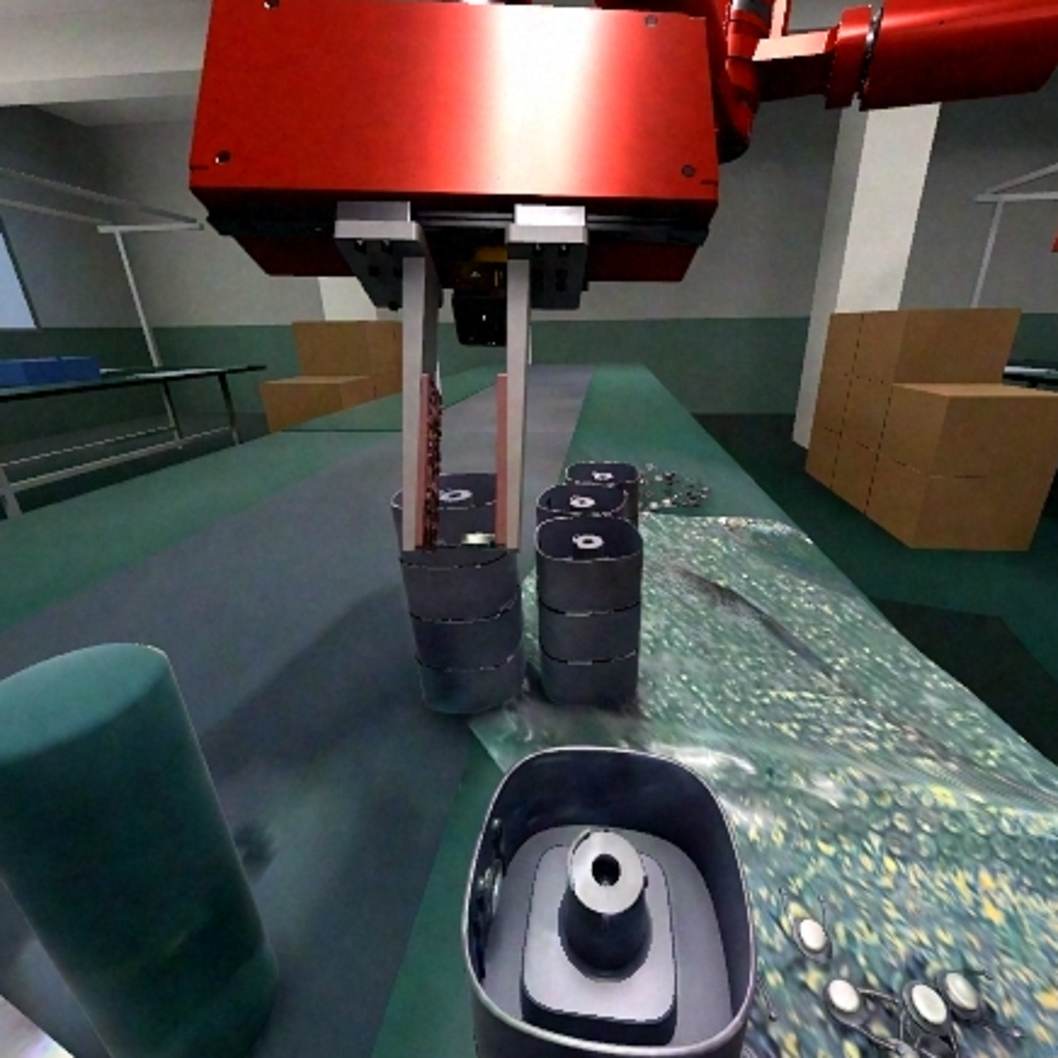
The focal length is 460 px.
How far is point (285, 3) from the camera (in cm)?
15.1
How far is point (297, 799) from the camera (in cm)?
30.5
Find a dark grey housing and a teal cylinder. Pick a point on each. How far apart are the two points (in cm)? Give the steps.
Dark grey housing: pixel (571, 974), depth ≈ 14.1 cm
Teal cylinder: pixel (134, 816), depth ≈ 14.7 cm
Gap across the image ≈ 14.5 cm
Depth gap = 14.7 - 14.1 = 0.6 cm
Straight-line distance = sqrt(gap across the image^2 + depth gap^2) = sqrt(14.5^2 + 0.6^2) = 14.5 cm
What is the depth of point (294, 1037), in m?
0.202
